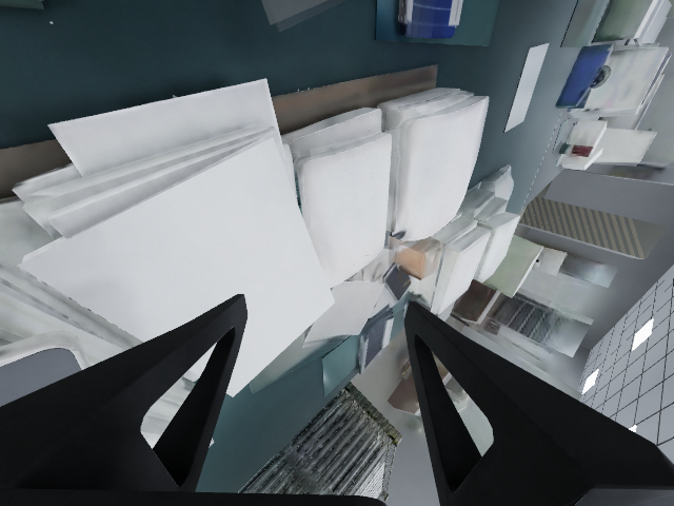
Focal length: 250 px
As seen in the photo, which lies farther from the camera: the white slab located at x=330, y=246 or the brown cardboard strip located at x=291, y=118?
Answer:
white slab
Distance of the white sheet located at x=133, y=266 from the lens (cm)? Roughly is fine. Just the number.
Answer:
17
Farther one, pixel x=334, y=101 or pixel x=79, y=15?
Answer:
pixel x=334, y=101
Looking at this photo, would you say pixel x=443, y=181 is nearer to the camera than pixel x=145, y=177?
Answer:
no
